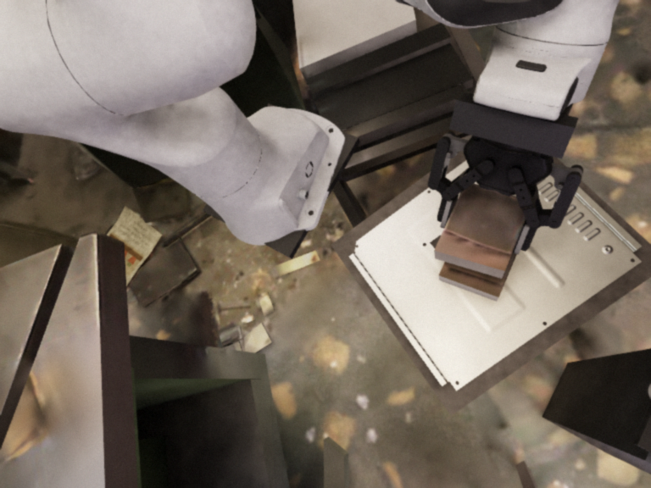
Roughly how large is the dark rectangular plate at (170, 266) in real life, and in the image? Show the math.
Physical span: about 22.4 cm
Edge pixels: (133, 291), (190, 255)
Span in the image = sqrt((190 - 133)^2 + (291 - 255)^2) = 67 px
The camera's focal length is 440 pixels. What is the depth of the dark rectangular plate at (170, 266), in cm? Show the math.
Depth = focal length * physical span / span in the image = 440 * 22.4 / 67 = 147.1 cm
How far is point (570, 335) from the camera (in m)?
1.049
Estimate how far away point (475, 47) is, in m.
0.870
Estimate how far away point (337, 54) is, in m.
0.891
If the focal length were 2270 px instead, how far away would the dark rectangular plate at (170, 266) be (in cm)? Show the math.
Depth = focal length * physical span / span in the image = 2270 * 22.4 / 67 = 758.9 cm
